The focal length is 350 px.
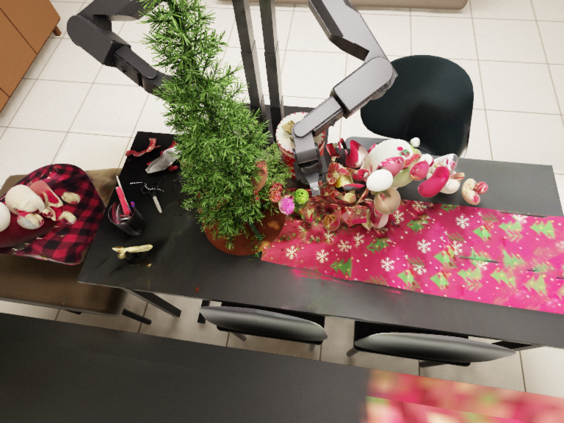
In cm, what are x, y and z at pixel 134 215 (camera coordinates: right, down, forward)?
(-46.9, 1.3, 110.9)

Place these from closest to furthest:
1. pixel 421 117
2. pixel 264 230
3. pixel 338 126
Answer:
pixel 264 230, pixel 421 117, pixel 338 126

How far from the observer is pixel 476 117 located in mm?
2285

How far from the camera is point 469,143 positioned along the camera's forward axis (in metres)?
2.20

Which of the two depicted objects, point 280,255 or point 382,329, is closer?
point 280,255

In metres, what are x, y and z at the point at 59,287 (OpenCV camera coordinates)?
(-0.864, 0.295, 1.357)

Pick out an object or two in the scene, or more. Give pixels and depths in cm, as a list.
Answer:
- tall black cup (118, 212): 115.9 cm
- plush toy (17, 228): 115.9 cm

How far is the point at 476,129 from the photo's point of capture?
2.24m

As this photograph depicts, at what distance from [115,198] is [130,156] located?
0.19 meters

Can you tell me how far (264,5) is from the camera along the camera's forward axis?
3.927ft

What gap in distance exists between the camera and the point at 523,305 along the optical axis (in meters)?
1.02

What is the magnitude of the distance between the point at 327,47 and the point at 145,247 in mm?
2209

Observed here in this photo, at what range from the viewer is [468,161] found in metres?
1.25

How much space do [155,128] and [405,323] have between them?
2045 mm

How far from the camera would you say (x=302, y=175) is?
42.99 inches

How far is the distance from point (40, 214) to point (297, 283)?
0.90 m

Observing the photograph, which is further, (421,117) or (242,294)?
(421,117)

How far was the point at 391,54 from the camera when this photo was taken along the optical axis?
101.79 inches
